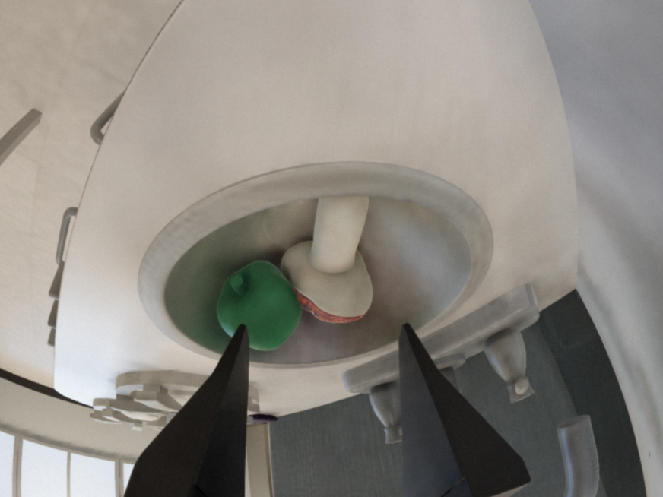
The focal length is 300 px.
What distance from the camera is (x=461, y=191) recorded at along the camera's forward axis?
88mm

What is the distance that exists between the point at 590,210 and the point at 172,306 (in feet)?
0.616

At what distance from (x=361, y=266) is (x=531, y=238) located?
0.288ft

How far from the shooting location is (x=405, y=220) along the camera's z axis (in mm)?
156

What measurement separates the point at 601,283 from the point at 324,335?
17.8 cm

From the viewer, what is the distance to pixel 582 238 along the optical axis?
4.90 inches

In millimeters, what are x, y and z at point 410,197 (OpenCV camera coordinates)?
(23, -15, 86)

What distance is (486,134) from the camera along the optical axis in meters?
0.073

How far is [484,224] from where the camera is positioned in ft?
0.338

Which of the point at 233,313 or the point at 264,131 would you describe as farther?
the point at 233,313

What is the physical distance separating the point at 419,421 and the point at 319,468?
0.357 meters

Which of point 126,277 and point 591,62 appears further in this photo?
point 126,277

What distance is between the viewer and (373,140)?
7.1 cm

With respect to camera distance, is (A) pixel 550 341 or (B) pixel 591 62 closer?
(B) pixel 591 62

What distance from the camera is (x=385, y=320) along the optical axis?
19.0cm

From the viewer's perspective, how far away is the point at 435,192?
8.6 cm

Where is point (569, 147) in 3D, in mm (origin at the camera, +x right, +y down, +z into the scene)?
(85, -35, 80)
